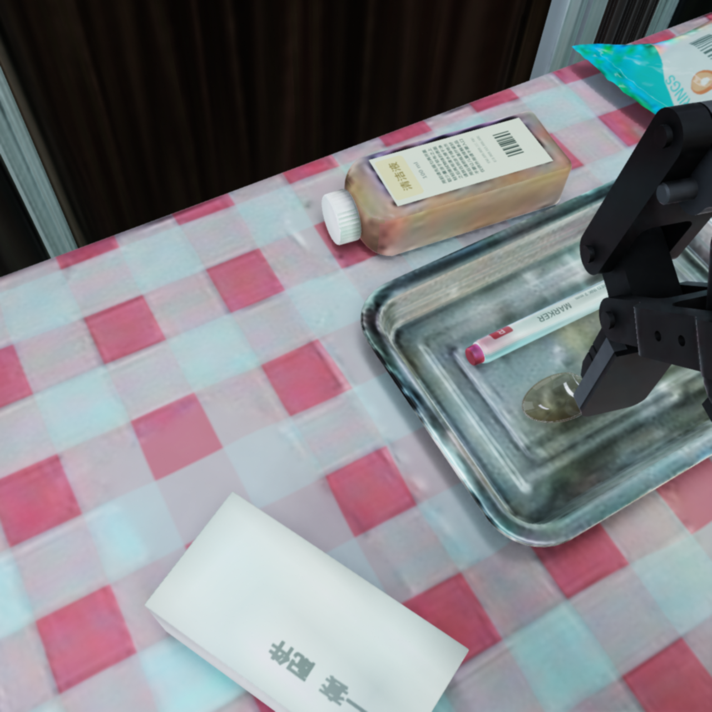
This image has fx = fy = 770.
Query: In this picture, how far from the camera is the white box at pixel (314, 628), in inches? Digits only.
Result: 13.1
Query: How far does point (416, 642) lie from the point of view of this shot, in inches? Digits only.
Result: 13.0
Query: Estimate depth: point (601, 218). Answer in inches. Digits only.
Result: 7.8
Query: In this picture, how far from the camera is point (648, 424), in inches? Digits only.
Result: 17.6
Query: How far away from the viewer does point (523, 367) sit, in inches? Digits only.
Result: 18.3
